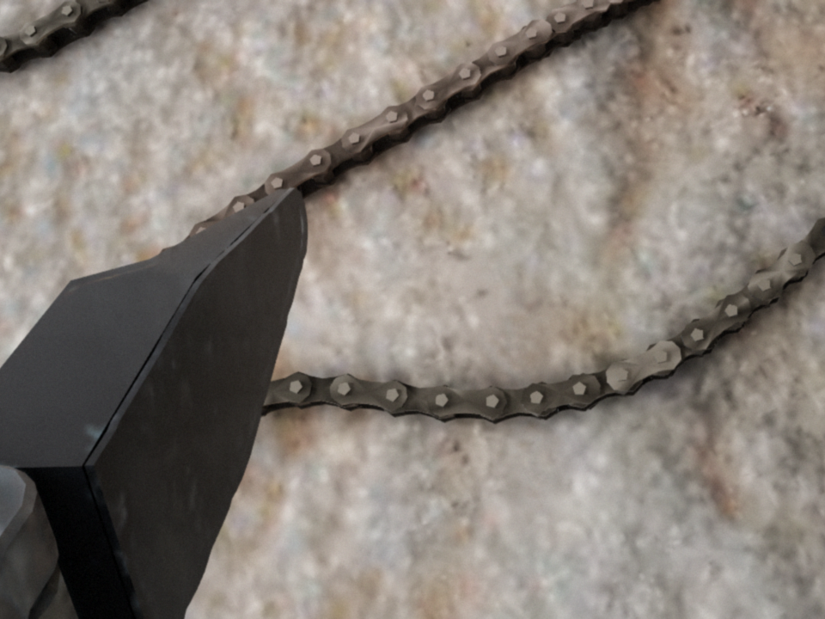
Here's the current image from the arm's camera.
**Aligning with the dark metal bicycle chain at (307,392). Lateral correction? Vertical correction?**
Left by 73 mm; down by 109 mm

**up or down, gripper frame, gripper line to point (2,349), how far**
Down by 113 mm

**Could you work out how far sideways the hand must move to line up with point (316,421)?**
Left by 72 mm

